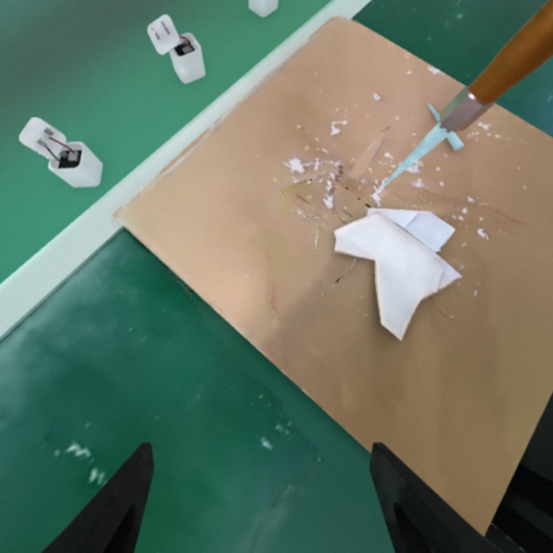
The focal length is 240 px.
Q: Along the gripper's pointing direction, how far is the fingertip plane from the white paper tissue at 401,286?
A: 13.2 centimeters.
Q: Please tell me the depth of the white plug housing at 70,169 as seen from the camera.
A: 22.7 centimeters.
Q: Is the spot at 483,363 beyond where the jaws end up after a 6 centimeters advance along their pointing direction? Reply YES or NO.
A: YES.
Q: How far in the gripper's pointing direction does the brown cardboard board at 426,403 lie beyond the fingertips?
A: 8.9 centimeters.
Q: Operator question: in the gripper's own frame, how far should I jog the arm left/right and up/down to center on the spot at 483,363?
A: 19.3 centimeters to the right, then 4.7 centimeters down.
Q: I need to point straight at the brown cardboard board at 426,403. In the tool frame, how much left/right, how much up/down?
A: 14.0 centimeters to the right, then 7.2 centimeters down.
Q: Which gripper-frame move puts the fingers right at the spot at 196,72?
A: 6.7 centimeters to the left, then 23.1 centimeters up, then 26.5 centimeters forward.
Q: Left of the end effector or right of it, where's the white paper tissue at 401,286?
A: Right.
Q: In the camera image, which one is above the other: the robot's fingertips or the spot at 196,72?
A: The spot at 196,72.
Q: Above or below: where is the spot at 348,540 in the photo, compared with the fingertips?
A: Below.
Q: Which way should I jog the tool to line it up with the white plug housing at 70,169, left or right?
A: Left.
